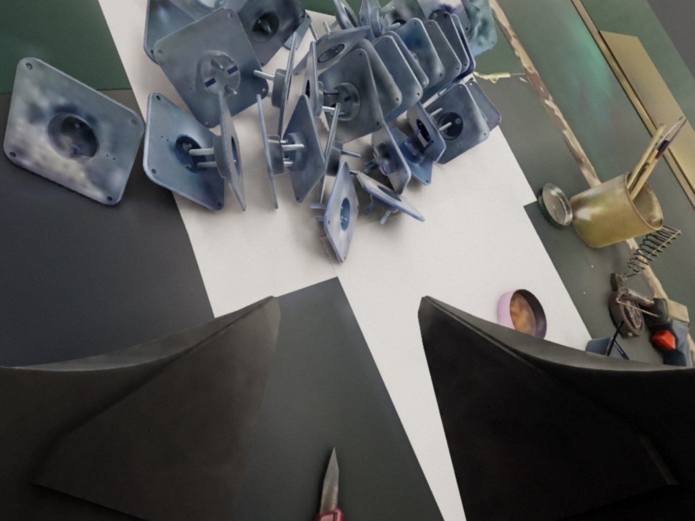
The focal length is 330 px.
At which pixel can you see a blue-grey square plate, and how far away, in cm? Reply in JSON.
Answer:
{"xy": [344, 192], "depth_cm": 26.4}

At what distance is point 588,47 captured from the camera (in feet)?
2.586

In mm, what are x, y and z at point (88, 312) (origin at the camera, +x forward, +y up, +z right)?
(198, -31, -155)

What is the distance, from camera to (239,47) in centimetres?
24.5

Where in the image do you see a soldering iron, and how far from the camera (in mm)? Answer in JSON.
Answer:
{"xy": [666, 314], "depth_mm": 480}

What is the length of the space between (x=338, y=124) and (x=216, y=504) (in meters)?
0.301

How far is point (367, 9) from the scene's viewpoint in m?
0.351

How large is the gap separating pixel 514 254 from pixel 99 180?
1.363ft

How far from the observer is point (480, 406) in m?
0.074

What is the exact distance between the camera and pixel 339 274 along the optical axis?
0.934ft

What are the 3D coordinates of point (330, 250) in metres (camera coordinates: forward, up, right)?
(0.287, 0.009, -0.015)

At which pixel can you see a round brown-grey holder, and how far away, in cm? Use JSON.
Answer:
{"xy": [640, 331], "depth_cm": 46.6}

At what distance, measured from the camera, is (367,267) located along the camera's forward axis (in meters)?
0.300

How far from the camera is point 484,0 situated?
1.370 feet

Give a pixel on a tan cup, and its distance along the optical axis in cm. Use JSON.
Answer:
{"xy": [612, 221], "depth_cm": 45.5}

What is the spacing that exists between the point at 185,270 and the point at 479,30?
0.469 meters

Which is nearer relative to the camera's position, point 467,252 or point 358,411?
point 358,411

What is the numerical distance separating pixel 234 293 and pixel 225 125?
0.372 ft

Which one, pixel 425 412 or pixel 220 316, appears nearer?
pixel 220 316

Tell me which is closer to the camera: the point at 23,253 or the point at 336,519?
the point at 23,253

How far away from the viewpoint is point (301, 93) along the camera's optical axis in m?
0.326
